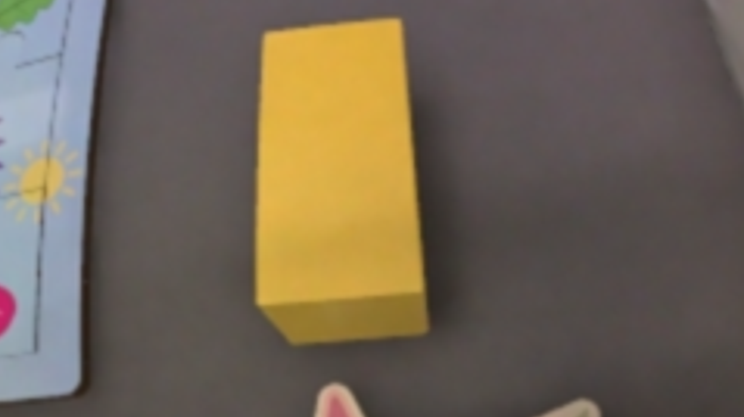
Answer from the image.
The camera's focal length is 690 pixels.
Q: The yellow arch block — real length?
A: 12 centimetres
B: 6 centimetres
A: B
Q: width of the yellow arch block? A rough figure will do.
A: 3 centimetres.
